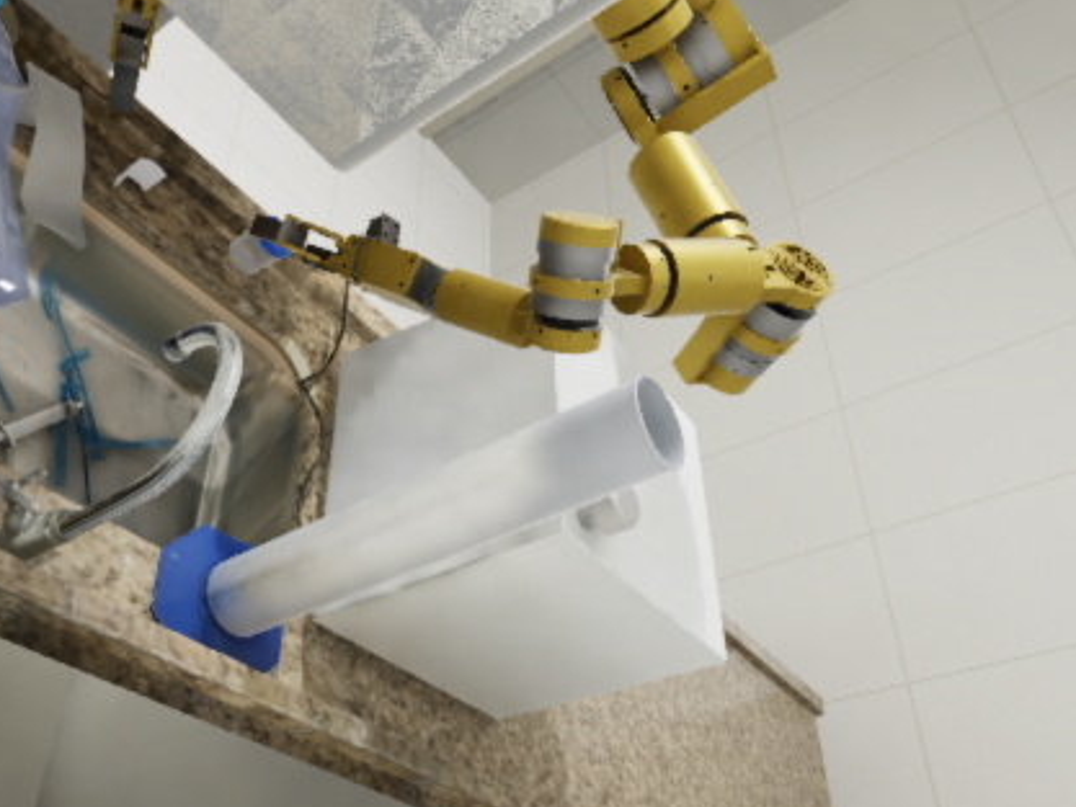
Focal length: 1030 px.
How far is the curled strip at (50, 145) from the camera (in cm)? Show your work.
True size ~ 15.6 cm
Endpoints: (36, 67), (67, 241)
Size in pixels = sqrt((67 - 36)**2 + (241 - 67)**2) = 177 px
Distance from the camera = focal length * true size / size in pixels = 1030 * 15.6 / 177 = 90.8 cm
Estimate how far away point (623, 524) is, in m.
0.850
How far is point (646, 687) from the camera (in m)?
1.583
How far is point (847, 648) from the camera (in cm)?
224.4
